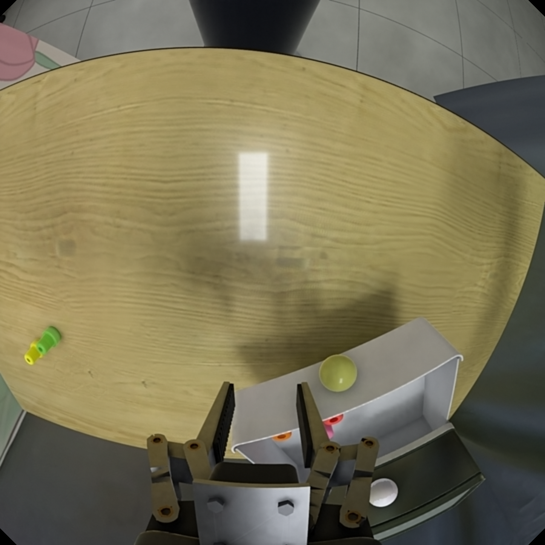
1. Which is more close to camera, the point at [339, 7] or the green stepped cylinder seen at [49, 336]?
green stepped cylinder seen at [49, 336]
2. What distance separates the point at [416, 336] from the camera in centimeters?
19
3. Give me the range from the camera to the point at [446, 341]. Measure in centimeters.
17
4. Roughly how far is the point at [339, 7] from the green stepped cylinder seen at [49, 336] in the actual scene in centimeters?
138
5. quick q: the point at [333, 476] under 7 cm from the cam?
no
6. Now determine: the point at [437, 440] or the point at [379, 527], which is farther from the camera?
point at [437, 440]
